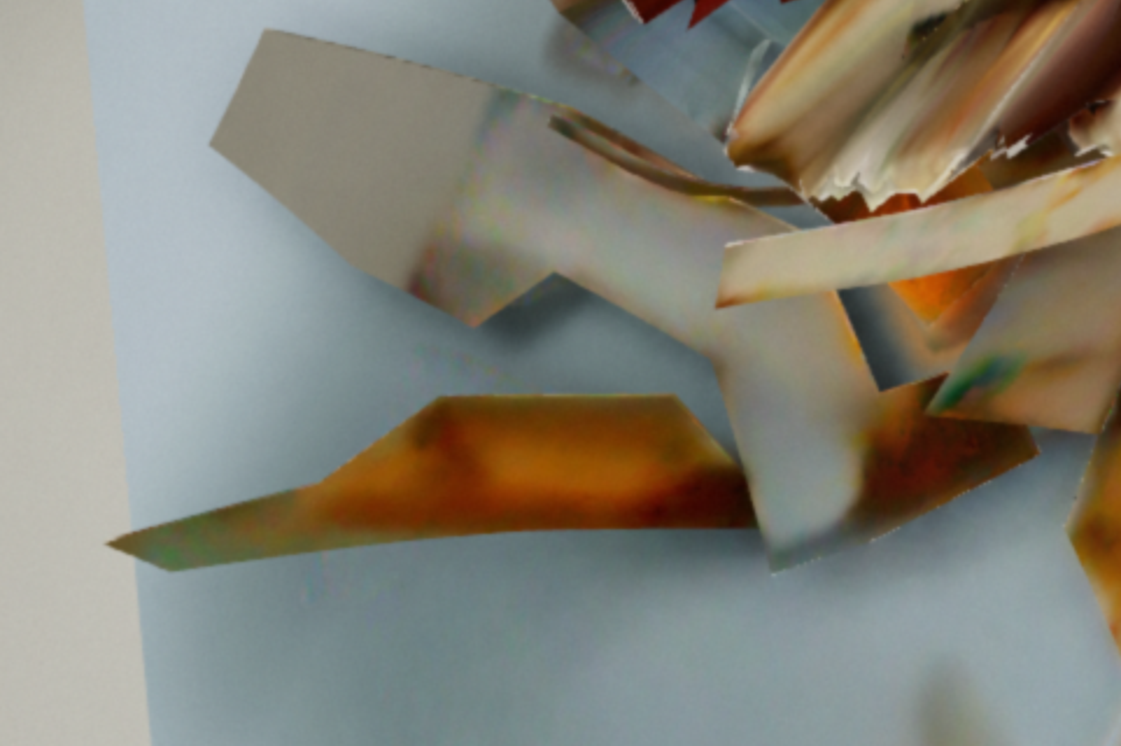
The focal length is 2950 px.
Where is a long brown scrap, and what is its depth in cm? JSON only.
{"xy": [672, 453], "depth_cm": 41.6}
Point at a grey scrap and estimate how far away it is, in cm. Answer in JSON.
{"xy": [406, 159], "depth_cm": 48.1}
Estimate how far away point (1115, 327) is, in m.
0.388
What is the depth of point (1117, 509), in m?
0.387
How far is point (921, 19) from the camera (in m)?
0.412
